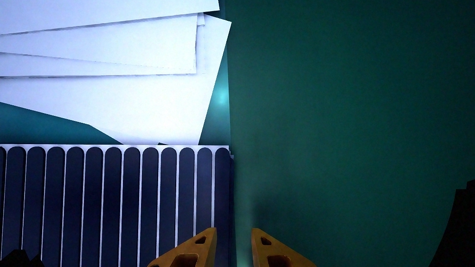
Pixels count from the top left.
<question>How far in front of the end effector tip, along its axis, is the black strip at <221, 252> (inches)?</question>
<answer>0.4 inches</answer>
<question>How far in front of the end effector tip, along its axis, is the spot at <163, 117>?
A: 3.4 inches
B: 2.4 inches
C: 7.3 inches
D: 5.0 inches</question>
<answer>B</answer>
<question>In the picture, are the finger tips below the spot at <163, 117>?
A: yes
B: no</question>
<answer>A</answer>
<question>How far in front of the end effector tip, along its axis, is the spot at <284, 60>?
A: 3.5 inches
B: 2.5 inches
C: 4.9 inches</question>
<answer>A</answer>
